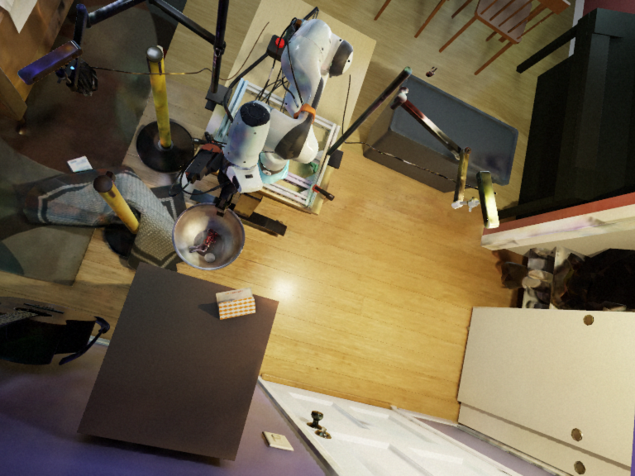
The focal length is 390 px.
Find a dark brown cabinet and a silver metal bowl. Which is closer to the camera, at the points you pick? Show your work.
Dark brown cabinet: at (197, 397), depth ≈ 94.8 cm
Silver metal bowl: at (225, 254), depth ≈ 113.2 cm
Depths: 94.8 < 113.2
Closer to the camera: dark brown cabinet
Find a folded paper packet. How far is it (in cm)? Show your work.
Pixel: (240, 303)
Edges: (217, 306), (254, 299)
Apparent size = √((254 − 217)² + (306 − 299)²) = 38 px
Actual size ≈ 9.4 cm
Depth = focal length × actual size / apparent size = 390 × 9.4 / 38 = 96.5 cm
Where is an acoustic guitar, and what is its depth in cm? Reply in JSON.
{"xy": [36, 344], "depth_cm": 127.5}
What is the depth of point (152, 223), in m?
2.149
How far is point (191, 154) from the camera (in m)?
2.483
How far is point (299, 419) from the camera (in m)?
1.647
